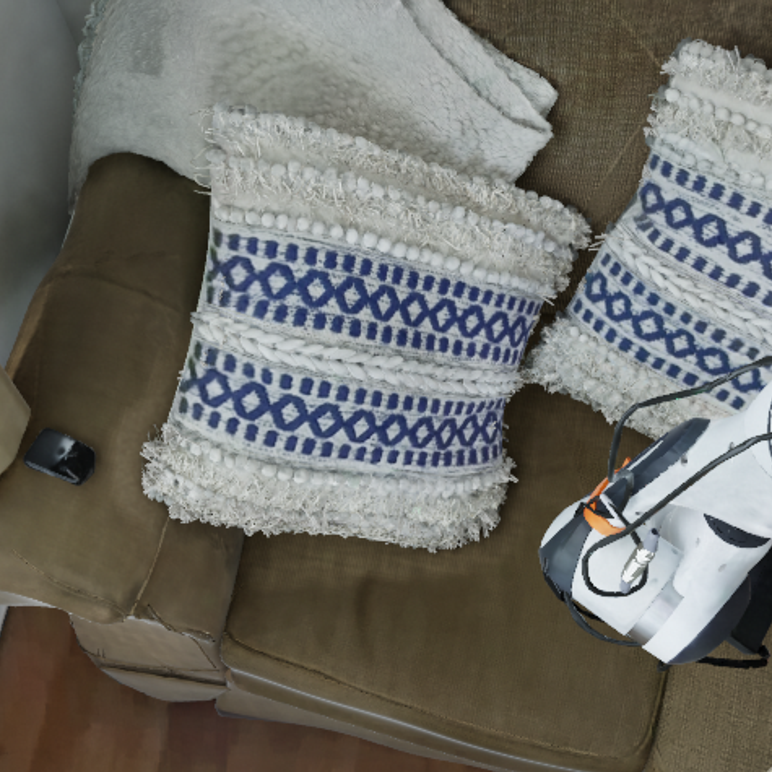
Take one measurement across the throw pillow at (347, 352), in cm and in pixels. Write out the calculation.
Actual size ≈ 43.9 cm
Edge pixels: (305, 531), (397, 149)
Apparent size = √((397 - 305)² + (531 - 149)²) = 393 px
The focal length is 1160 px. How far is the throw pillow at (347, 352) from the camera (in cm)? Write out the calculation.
Distance = focal length · actual size / apparent size = 1160 · 43.9 / 393 = 129.6 cm
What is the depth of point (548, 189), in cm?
141.9
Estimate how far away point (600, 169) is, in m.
1.39
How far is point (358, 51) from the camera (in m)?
1.31
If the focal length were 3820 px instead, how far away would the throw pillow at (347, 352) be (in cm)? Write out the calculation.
Distance = focal length · actual size / apparent size = 3820 · 43.9 / 393 = 426.7 cm
